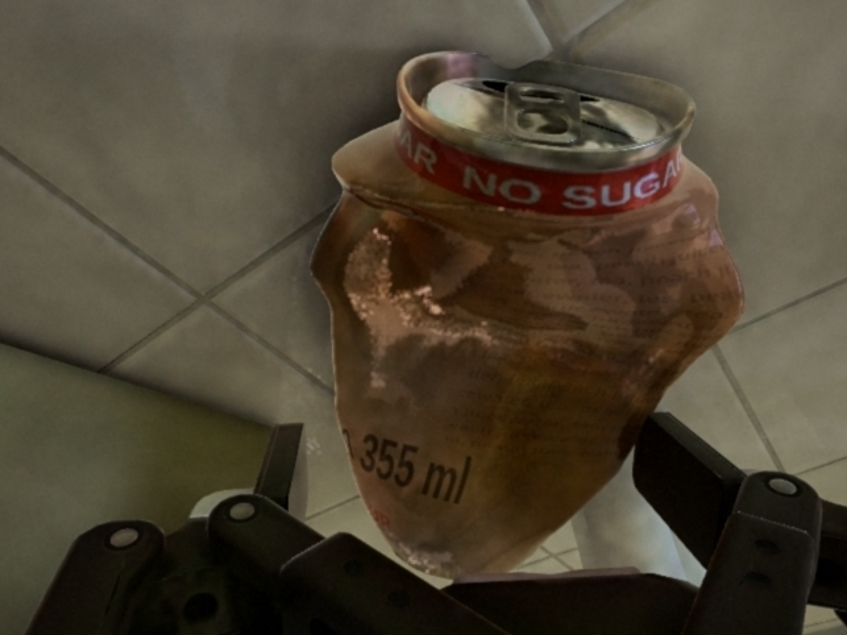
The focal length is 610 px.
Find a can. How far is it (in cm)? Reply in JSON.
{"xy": [476, 215], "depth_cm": 10.1}
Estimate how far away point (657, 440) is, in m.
0.147
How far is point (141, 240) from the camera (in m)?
0.155
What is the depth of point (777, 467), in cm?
25.6
